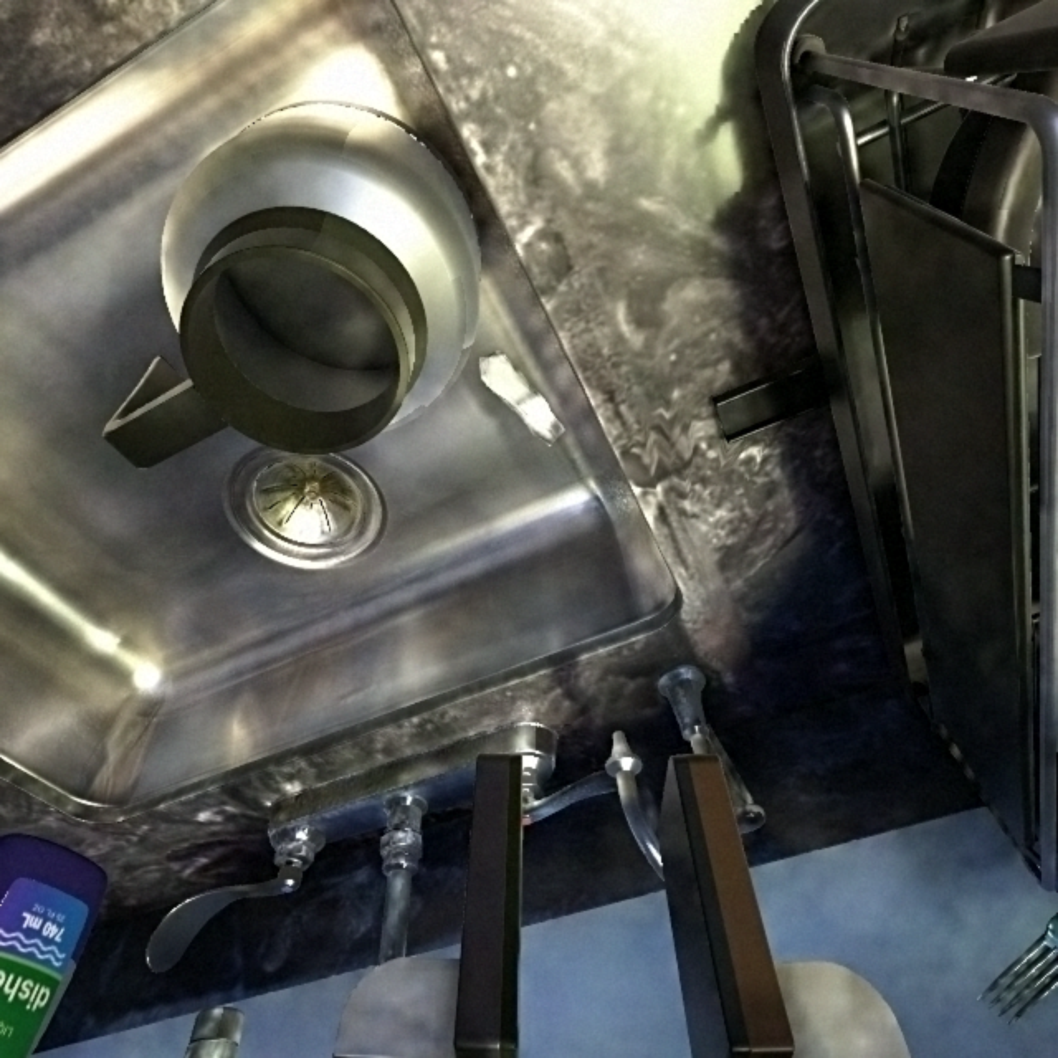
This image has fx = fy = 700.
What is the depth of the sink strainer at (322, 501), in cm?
56.5
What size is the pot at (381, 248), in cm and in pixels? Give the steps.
Physical size ~ 18.7 cm
Opposite edges: (270, 447), (371, 107)
Apparent size = sqrt((371 - 270)**2 + (447 - 107)**2) = 355 px
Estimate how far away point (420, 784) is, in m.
0.521
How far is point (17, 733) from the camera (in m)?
0.552
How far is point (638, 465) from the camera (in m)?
0.380
